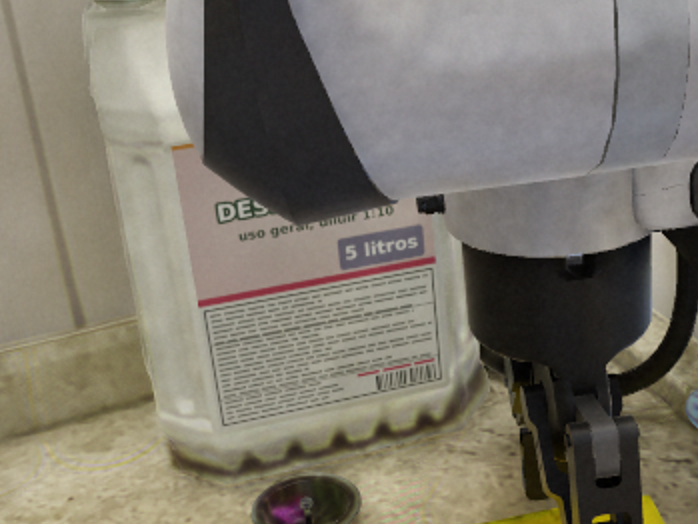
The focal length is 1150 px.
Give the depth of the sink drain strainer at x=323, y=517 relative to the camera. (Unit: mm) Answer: About 603 millimetres
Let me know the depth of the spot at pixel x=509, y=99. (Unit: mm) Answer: About 287 millimetres
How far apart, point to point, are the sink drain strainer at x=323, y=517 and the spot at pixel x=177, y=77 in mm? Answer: About 351 millimetres
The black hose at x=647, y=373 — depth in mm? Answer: About 607 millimetres
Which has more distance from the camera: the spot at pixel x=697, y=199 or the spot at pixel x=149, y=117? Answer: The spot at pixel x=149, y=117
